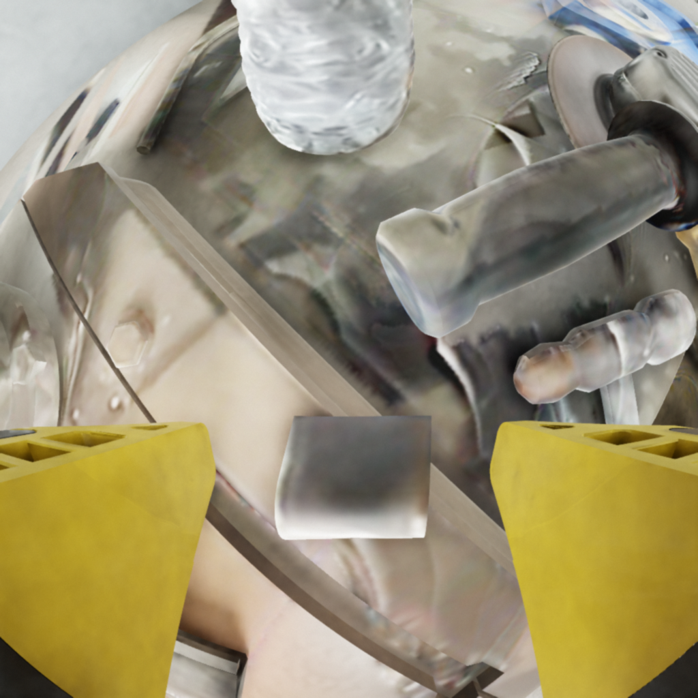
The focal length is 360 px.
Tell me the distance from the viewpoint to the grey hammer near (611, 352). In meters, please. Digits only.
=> 0.103
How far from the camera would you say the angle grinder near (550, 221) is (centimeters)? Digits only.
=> 7.0
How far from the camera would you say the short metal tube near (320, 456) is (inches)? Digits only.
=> 2.9
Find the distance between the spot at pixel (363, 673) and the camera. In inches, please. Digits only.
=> 3.0
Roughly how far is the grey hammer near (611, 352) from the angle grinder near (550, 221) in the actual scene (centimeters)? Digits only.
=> 6.3
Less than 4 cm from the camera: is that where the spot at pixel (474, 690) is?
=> nope
